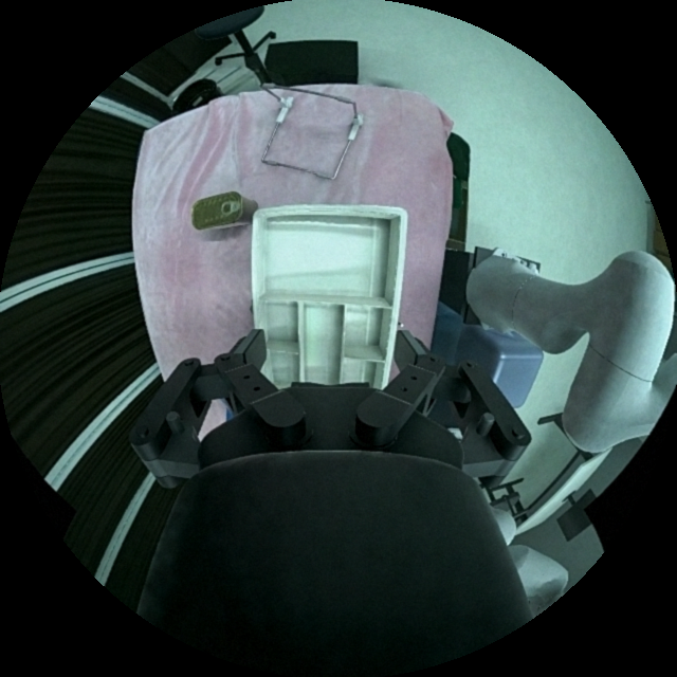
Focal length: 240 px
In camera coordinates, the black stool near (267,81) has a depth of 25.0 inches.
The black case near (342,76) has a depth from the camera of 24.6 inches.
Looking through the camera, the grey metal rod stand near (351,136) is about 12.5 inches away.
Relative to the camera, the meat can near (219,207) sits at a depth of 12.0 inches.
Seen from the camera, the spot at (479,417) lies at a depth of 3.1 inches.
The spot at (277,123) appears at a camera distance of 11.9 inches.
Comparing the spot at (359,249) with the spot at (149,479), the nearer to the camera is the spot at (359,249).
